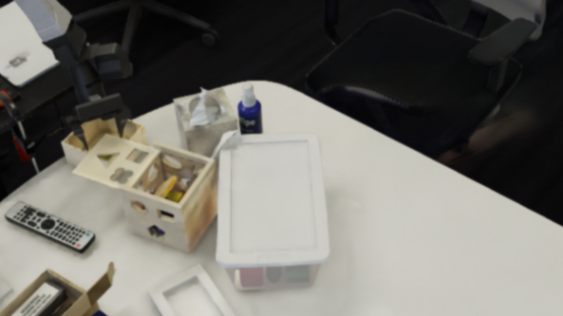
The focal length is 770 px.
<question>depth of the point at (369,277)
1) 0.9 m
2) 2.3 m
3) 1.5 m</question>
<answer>3) 1.5 m</answer>
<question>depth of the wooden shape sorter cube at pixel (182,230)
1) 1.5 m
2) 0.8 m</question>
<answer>1) 1.5 m</answer>
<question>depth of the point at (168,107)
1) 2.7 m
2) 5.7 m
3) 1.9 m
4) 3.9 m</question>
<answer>3) 1.9 m</answer>
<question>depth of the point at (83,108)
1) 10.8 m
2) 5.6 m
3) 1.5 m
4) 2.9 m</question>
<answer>3) 1.5 m</answer>
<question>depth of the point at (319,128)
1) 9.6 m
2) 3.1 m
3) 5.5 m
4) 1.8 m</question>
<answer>4) 1.8 m</answer>
